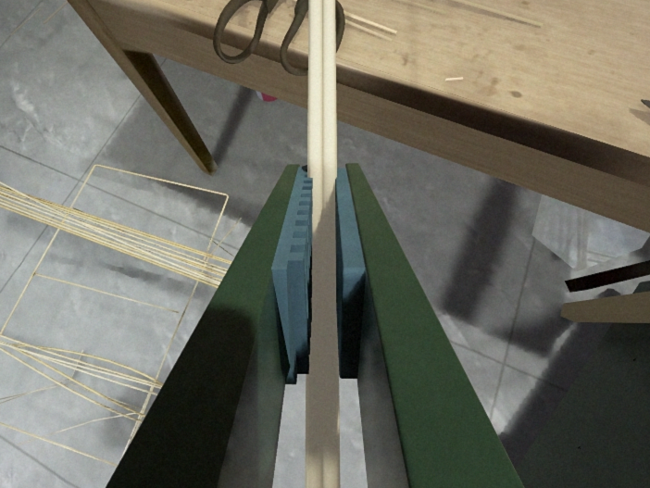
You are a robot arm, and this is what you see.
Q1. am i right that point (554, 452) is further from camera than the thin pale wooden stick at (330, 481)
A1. yes

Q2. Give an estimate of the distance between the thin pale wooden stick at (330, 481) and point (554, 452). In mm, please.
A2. 580 millimetres

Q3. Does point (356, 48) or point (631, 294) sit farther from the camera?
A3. point (631, 294)

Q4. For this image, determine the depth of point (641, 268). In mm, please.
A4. 493 millimetres

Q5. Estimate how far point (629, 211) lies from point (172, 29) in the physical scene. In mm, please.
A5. 489 millimetres

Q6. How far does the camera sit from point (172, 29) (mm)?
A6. 312 millimetres

